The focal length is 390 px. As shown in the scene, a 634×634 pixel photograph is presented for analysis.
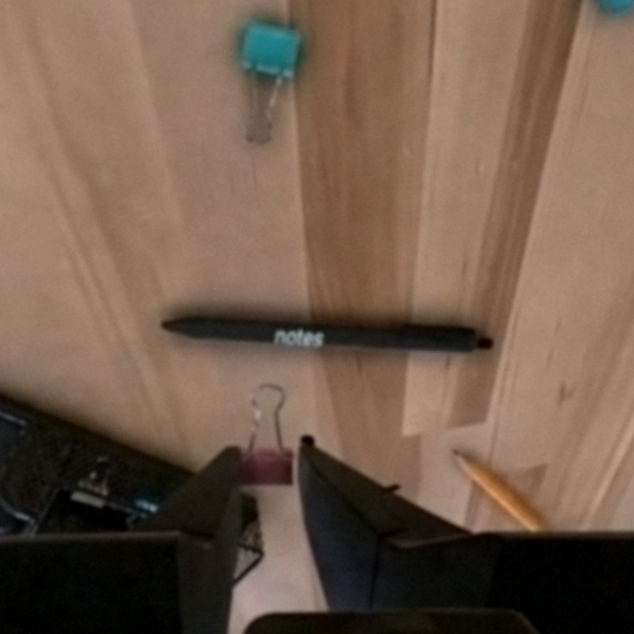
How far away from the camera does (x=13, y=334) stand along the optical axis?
0.138 m

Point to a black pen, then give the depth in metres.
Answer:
(362,338), 0.168 metres

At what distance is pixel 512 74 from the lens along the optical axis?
16.0 cm

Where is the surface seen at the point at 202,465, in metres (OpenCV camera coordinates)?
(-0.062, 0.081, 0.183)

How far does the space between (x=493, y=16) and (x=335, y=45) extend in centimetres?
4.8

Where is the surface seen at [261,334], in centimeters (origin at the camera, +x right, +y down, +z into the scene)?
(-2.5, 1.1, 15.6)

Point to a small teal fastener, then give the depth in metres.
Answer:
(257, 43), 0.130 metres

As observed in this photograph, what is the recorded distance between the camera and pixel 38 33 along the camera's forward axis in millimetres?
118

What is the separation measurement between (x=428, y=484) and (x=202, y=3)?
0.232 meters

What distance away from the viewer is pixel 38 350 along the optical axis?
0.143 meters

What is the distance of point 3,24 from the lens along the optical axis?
0.115 metres

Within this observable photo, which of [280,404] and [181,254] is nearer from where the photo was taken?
[280,404]

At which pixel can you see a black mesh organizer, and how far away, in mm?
(11, 463), 118 mm

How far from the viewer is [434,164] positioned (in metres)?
0.163

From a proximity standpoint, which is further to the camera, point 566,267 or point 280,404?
point 566,267

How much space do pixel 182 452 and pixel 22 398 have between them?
77 millimetres

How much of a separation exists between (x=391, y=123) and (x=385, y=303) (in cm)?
6.3

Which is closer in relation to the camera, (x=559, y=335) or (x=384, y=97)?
(x=384, y=97)

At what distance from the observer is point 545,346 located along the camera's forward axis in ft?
0.678

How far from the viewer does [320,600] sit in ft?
0.818

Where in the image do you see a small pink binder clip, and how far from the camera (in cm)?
(280, 468), 10.0 cm
